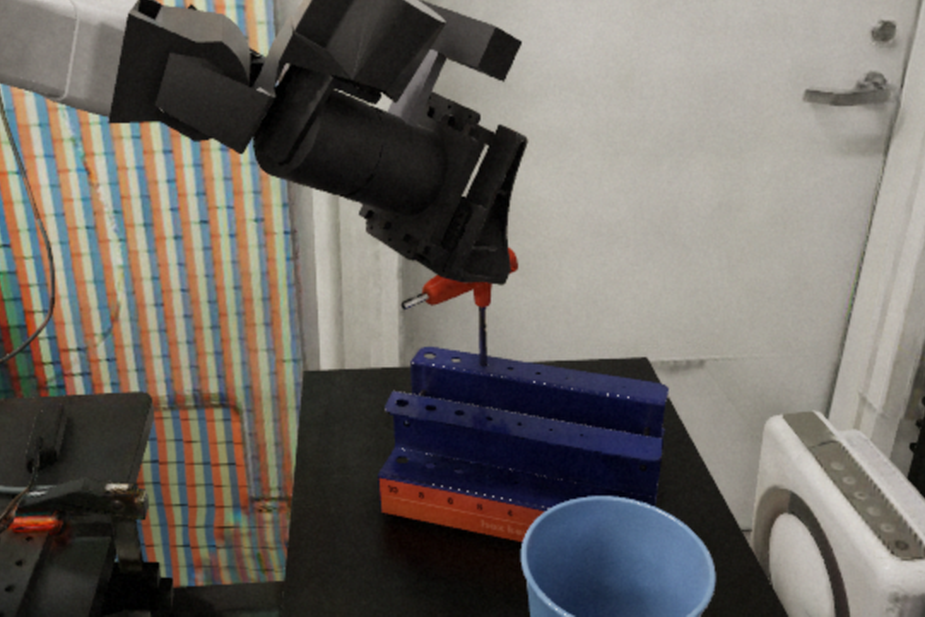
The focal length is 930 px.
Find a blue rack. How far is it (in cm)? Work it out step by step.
Position in the image: (546, 428)
Edge pixels: (395, 431), (659, 473)
Size in pixels = sqrt((659 - 395)**2 + (473 - 431)**2) = 267 px
Actual size ~ 18.9 cm
Distance = focal length * actual size / size in pixels = 930 * 18.9 / 267 = 65.8 cm
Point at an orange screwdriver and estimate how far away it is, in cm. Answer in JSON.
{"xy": [440, 294], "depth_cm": 63.0}
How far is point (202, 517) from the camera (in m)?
1.676
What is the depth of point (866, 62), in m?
1.607
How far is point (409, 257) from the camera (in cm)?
58.0
